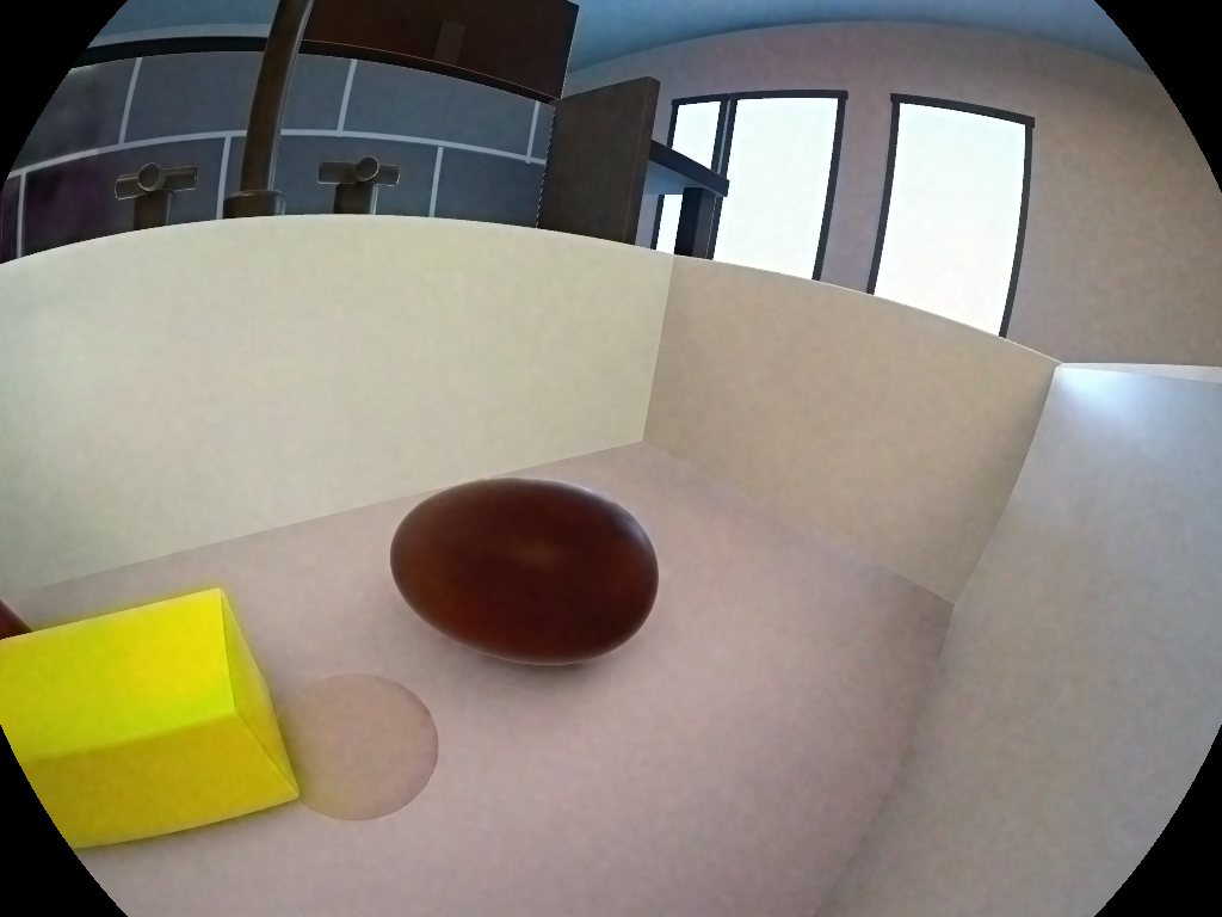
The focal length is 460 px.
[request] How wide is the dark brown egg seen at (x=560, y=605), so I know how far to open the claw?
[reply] approx. 3.6 centimeters
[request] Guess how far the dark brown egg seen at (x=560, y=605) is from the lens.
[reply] approx. 7.4 centimeters
